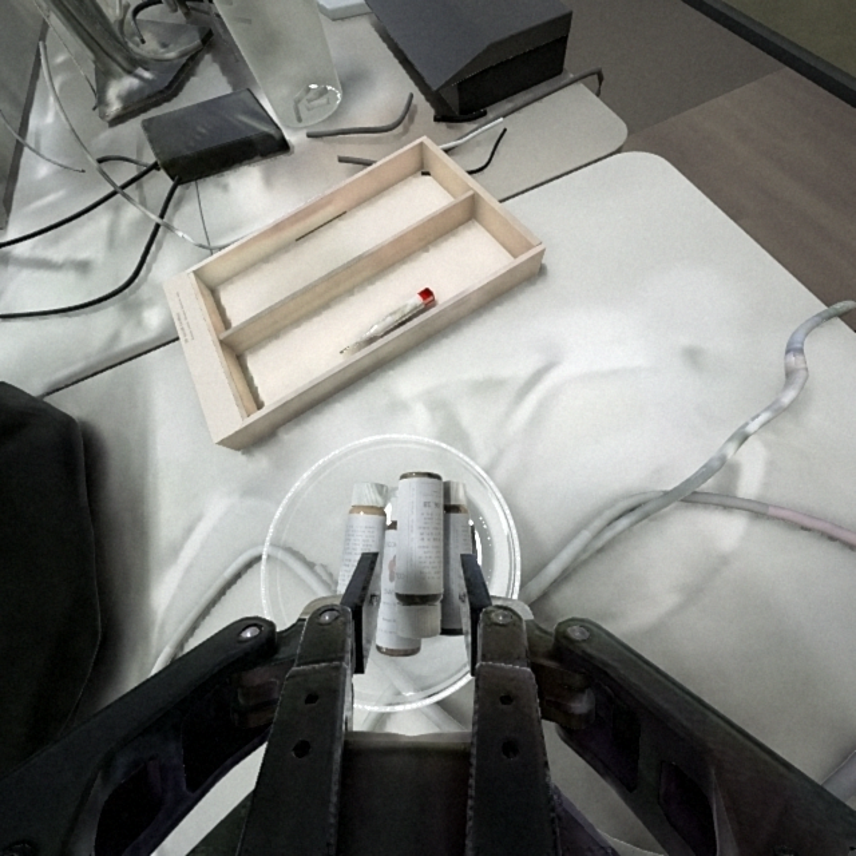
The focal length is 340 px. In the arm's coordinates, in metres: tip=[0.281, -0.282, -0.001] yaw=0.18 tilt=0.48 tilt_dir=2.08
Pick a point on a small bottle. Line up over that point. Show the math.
Small bottle: pixel (412, 558)
Spot straight below the gripper: (428, 571)
Error right in the picture ≈ -0.007 m
Error up in the picture ≈ 0.005 m
Picture right, in the arm's axes = (cos(yaw), sin(yaw)) = (cos(0.18), sin(0.18)) = (0.984, 0.179)
Picture up, in the arm's axes = (-sin(yaw), cos(yaw)) = (-0.179, 0.984)
Move = error right · picture right + error up · picture up = -0.007 · (0.984, 0.179) + 0.005 · (-0.179, 0.984) = (-0.008, 0.004) m
New position = tip + move = (0.281, -0.282) + (-0.008, 0.004) = (0.273, -0.278) m
Distance to move = √((-0.008)² + 0.004²) = 0.009 m
Lined up already (within 0.02 m)? 0.009 < 0.02, so yes
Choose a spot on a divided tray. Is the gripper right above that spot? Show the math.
Divided tray: pixel (256, 349)
Spot straight below the gripper: (428, 571)
Error right in the picture ≈ -0.170 m
Error up in the picture ≈ 0.179 m
Picture right, in the arm's axes = (cos(yaw), sin(yaw)) = (cos(0.18), sin(0.18)) = (0.984, 0.179)
Picture up, in the arm's axes = (-sin(yaw), cos(yaw)) = (-0.179, 0.984)
Move = error right · picture right + error up · picture up = -0.170 · (0.984, 0.179) + 0.179 · (-0.179, 0.984) = (-0.199, 0.146) m
New position = tip + move = (0.281, -0.282) + (-0.199, 0.146) = (0.082, -0.136) m
Distance to move = √((-0.199)² + 0.146²) = 0.247 m
Lined up (within 0.02 m)? 0.247 ≥ 0.02, so no
